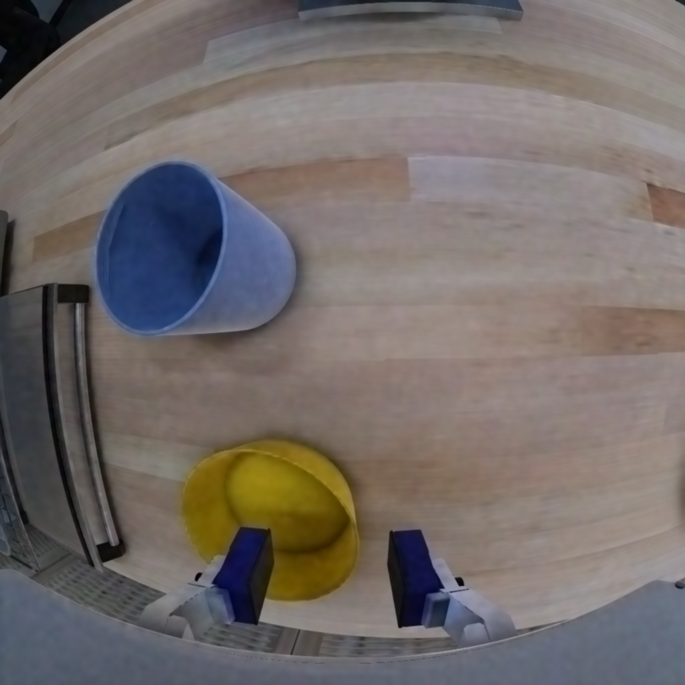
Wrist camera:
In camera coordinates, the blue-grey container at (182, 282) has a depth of 8.2 inches.
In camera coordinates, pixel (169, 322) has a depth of 6.6 inches.
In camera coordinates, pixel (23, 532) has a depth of 7.1 inches.
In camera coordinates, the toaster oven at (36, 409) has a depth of 9.2 inches.
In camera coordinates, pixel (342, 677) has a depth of 1.7 inches.
